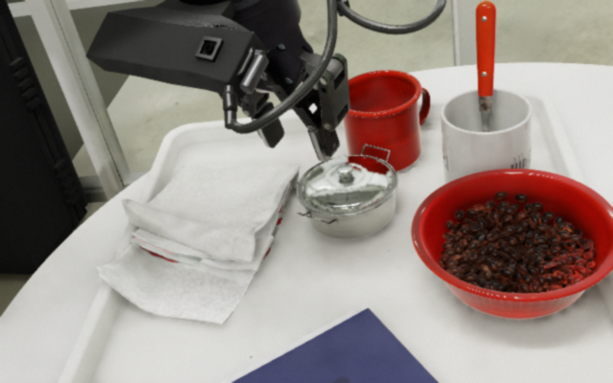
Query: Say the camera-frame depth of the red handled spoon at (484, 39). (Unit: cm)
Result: 65.5 cm
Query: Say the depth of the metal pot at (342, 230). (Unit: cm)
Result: 66.3 cm
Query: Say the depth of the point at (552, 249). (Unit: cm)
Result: 58.1 cm
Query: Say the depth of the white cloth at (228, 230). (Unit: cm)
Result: 67.7 cm
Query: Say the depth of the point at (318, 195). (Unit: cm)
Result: 66.6 cm
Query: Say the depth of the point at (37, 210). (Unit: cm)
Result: 189.4 cm
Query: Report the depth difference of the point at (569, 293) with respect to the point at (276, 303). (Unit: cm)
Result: -12.4 cm
